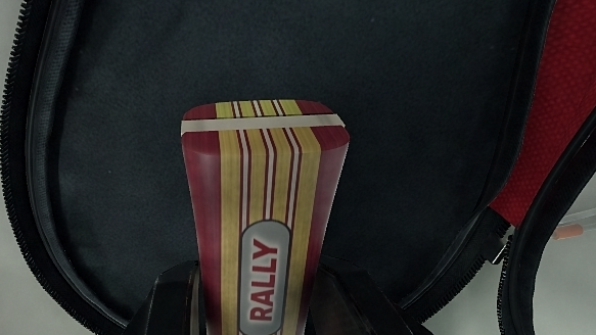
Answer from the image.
Check which of the spot at (410, 303) and the spot at (112, 108) is farther from the camera.
The spot at (410, 303).

the depth at the spot at (49, 206), in centimeters?
11.9 cm.

Is the spot at (305, 15) located more distant from the camera compared to the spot at (502, 206)?
No.

The spot at (568, 92) is how far from the camera, in centimeters?
12.5 cm.

Taking 20 cm as the threshold, is the spot at (119, 192) beyond it from the camera?
No.

how far away is the spot at (502, 206) from the spot at (305, 15)
Measure in centimeters.
9.7 cm.

